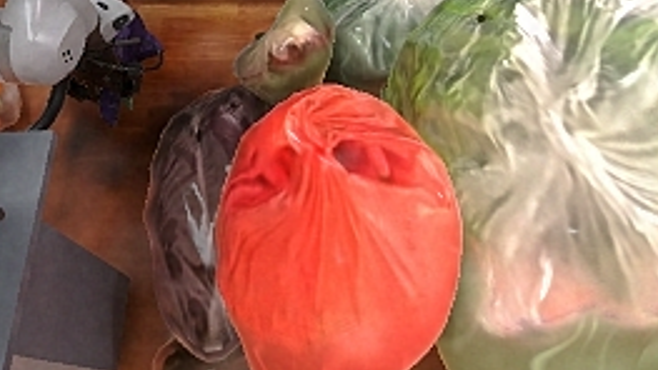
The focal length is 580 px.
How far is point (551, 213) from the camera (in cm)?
60.1
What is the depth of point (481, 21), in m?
0.671
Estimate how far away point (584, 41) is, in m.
0.634
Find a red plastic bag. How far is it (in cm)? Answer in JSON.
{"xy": [313, 203], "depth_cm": 59.9}
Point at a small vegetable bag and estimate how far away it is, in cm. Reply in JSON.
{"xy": [286, 48], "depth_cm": 77.7}
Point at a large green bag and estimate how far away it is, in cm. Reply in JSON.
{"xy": [611, 296], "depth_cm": 57.3}
